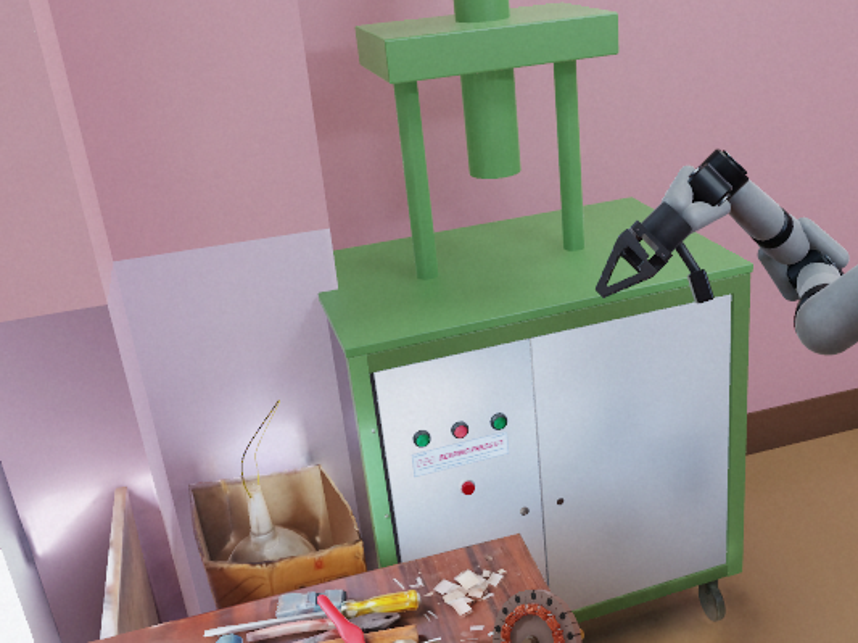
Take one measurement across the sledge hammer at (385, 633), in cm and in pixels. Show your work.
True size ≈ 7.5 cm
Edge pixels: (363, 633), (418, 633)
Apparent size = 418 - 363 = 55 px
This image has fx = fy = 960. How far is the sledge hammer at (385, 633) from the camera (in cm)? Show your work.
Distance from the camera = focal length · true size / apparent size = 960 · 7.5 / 55 = 130.9 cm
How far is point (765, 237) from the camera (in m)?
1.430
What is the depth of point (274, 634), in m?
1.342
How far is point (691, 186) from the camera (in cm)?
127.8
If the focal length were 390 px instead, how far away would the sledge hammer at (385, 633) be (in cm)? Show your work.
Distance from the camera = focal length · true size / apparent size = 390 · 7.5 / 55 = 53.2 cm
